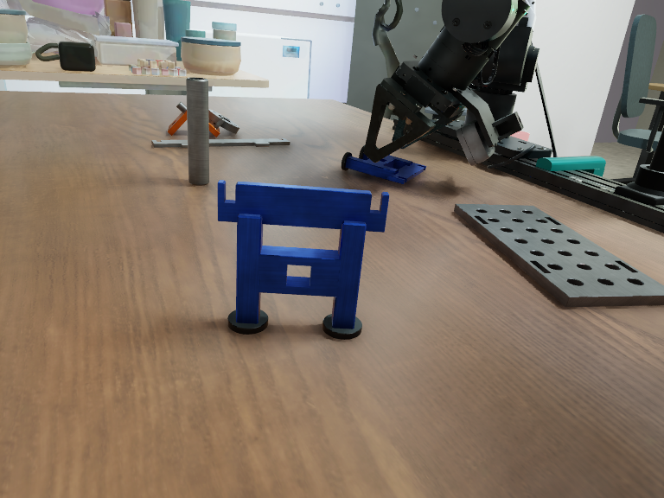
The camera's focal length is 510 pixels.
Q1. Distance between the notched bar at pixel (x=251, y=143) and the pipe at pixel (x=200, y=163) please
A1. They're about 197 millimeters apart.

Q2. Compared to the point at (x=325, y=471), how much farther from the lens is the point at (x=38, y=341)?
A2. It's 59 millimeters deeper.

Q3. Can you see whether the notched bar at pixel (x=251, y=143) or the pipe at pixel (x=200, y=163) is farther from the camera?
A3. It's the notched bar.

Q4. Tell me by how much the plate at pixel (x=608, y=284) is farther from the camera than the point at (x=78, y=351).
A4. Around 111 millimeters deeper.

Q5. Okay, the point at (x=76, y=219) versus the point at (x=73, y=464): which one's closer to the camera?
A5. Going with the point at (x=73, y=464).

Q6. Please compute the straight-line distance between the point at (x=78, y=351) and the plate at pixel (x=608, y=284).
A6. About 336 millimeters, straight-line.

